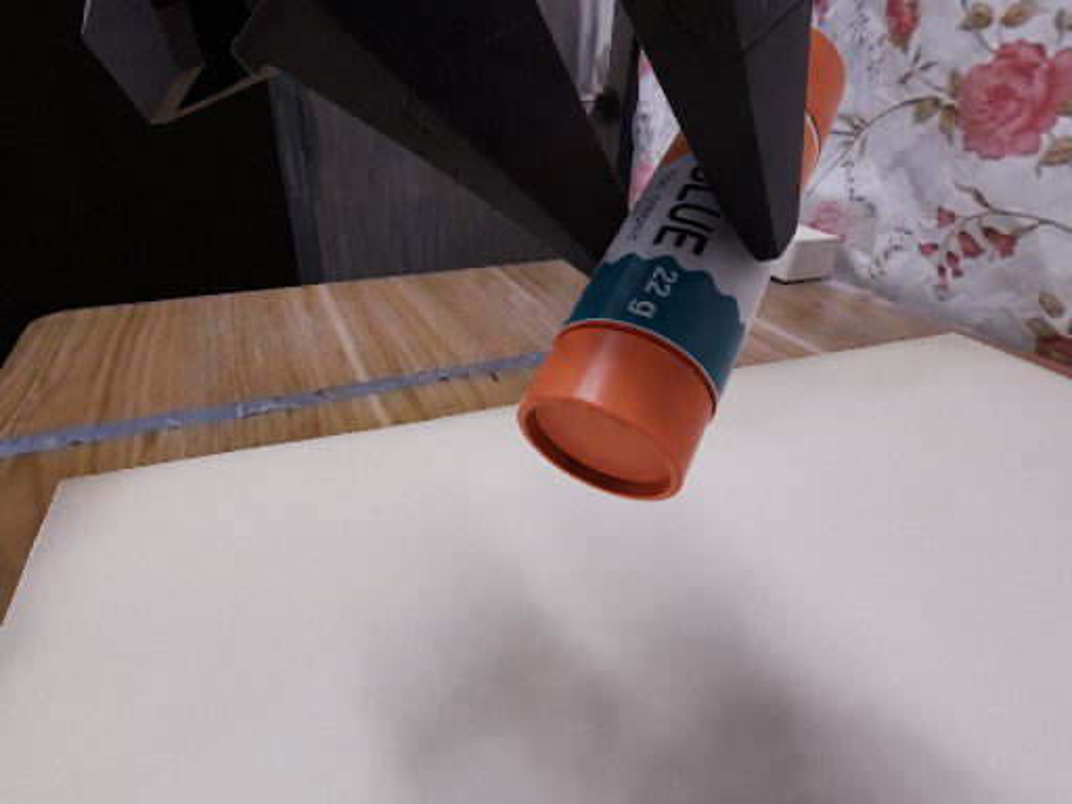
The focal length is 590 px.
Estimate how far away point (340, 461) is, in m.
0.300
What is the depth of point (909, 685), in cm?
20.6
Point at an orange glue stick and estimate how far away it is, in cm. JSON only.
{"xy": [643, 365], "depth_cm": 8.2}
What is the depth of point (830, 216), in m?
0.671
